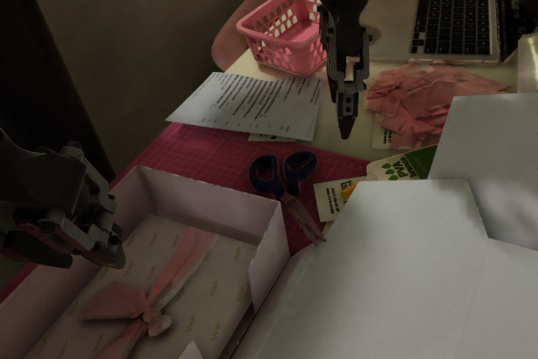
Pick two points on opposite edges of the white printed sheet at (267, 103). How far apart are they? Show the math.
True span ~ 17.8 cm
Edge pixels: (192, 93), (318, 110)
Span in pixels = sqrt((318 - 192)**2 + (110 - 93)**2) = 127 px
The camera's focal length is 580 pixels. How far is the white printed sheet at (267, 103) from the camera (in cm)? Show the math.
Distance = focal length * true span / span in pixels = 580 * 17.8 / 127 = 81.3 cm
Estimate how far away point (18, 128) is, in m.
0.669
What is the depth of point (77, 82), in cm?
122.8
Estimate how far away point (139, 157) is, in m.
0.716
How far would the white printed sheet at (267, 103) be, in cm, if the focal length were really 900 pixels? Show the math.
Distance = focal length * true span / span in pixels = 900 * 17.8 / 127 = 126.1 cm
